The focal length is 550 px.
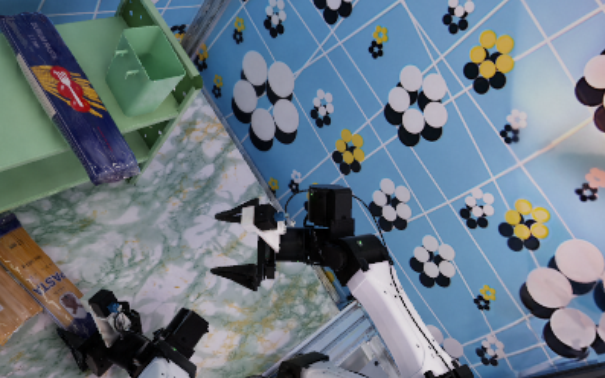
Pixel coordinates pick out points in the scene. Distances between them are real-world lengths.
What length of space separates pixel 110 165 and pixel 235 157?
1.790 feet

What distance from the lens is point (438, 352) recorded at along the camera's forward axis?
740 mm

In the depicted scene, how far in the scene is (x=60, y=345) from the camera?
89.5 cm

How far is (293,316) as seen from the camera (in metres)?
1.17

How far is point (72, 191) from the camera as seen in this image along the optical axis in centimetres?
102.4

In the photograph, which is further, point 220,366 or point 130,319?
point 220,366

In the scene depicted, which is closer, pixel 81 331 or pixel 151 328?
pixel 81 331

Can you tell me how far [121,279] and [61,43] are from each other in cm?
42.9

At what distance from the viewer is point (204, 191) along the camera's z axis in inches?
46.64

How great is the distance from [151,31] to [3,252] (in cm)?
42.9

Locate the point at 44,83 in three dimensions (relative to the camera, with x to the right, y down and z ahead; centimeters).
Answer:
(-34.6, -14.2, 74.1)

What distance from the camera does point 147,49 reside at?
83.5cm

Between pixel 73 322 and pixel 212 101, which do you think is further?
pixel 212 101

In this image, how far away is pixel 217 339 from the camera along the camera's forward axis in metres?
1.05

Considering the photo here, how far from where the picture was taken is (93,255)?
3.253 ft

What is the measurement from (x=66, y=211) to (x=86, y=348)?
0.911ft

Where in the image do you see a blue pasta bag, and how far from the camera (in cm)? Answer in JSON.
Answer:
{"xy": [105, 160], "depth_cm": 73.6}

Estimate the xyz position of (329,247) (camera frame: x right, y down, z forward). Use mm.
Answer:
(41, 88, 819)

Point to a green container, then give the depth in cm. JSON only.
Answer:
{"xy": [147, 67], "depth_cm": 85.0}
